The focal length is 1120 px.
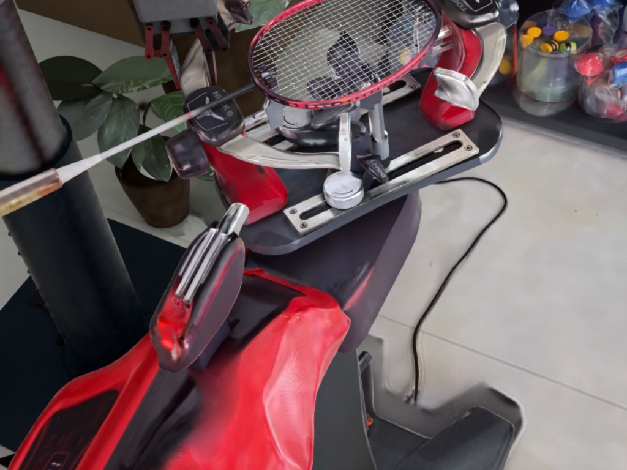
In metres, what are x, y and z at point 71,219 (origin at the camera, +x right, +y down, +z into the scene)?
(-0.381, -0.025, 1.762)

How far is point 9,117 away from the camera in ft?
5.19

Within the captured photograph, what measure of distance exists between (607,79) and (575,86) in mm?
117

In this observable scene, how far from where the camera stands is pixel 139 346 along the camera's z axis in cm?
135.7

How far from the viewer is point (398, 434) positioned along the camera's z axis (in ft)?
7.22

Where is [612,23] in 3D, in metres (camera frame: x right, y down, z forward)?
(0.716, -0.507, 2.676)

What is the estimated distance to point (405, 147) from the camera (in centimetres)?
154.9

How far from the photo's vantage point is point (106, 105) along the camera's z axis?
236.9 centimetres

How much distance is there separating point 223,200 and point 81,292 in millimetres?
477

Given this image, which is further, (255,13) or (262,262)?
(255,13)

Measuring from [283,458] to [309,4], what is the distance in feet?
1.90

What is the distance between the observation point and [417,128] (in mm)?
1569

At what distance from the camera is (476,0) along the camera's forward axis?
1437 mm

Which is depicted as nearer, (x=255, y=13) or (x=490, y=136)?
(x=490, y=136)

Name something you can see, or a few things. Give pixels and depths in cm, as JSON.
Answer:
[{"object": "black cable", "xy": [417, 329], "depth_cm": 239.9}]

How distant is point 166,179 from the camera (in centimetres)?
242.6

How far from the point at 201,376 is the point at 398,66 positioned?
5.219ft
